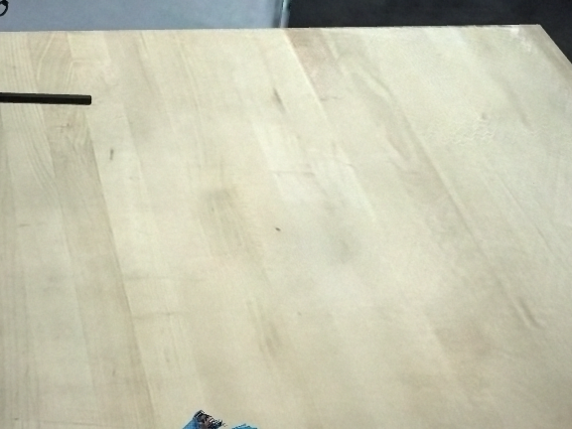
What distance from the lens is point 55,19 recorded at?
9.247 feet

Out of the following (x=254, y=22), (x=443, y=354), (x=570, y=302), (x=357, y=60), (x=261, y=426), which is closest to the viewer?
(x=261, y=426)

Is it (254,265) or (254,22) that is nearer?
(254,265)

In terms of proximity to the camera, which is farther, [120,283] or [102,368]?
[120,283]

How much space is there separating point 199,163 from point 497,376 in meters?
0.387

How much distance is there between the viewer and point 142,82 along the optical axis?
4.872 feet

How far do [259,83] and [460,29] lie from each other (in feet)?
0.988

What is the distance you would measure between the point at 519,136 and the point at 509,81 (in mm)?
120

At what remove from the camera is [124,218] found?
4.189 ft

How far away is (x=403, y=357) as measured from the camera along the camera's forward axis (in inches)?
45.58

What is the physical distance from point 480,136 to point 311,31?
0.271 m

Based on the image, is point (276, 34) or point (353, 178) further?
point (276, 34)

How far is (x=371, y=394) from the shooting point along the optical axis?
111.6 cm

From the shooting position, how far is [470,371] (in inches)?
45.38

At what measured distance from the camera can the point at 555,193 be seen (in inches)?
54.91

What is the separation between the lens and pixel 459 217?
1339 millimetres

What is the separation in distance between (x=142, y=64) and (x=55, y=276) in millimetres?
393

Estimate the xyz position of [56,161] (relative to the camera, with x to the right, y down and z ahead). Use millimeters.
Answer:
(-224, -52, 1343)

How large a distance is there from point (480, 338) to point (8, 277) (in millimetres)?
410

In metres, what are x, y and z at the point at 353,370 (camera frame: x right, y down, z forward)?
(0.055, 0.129, 1.137)

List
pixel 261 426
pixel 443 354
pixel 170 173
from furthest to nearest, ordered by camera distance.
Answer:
pixel 170 173, pixel 443 354, pixel 261 426

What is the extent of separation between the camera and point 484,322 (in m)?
1.209

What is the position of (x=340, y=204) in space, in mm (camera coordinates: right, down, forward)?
(52, -10, 1336)
